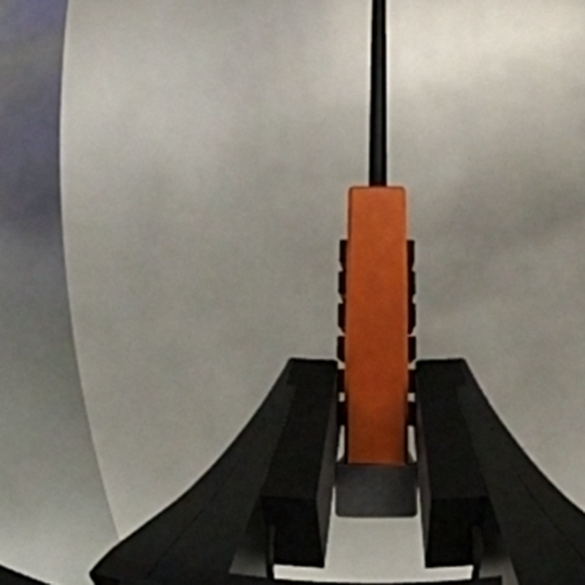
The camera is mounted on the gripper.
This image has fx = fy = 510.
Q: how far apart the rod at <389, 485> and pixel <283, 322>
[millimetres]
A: The distance is about 99 millimeters.
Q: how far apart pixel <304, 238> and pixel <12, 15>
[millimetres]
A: The distance is about 1573 millimeters.
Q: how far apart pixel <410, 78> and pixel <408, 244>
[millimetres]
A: The distance is about 114 millimeters.
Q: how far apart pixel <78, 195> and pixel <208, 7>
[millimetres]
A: The distance is about 109 millimeters.
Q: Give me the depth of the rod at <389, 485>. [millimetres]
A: The depth is 106 millimeters.
